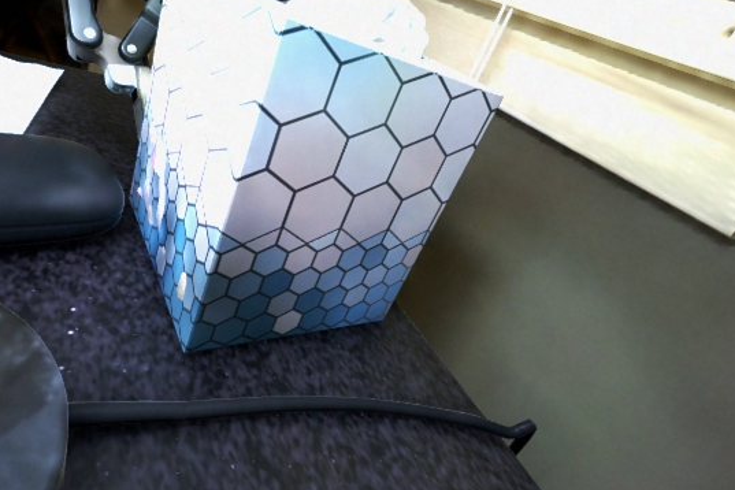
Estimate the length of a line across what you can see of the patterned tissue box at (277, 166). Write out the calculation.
True span ≈ 15.1 cm
Edge pixels: (139, 142), (450, 196)
Span in pixels = sqrt((450 - 139)^2 + (196 - 142)^2) = 316 px
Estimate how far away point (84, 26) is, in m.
0.212
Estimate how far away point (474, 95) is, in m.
0.175
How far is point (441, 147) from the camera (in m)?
0.182
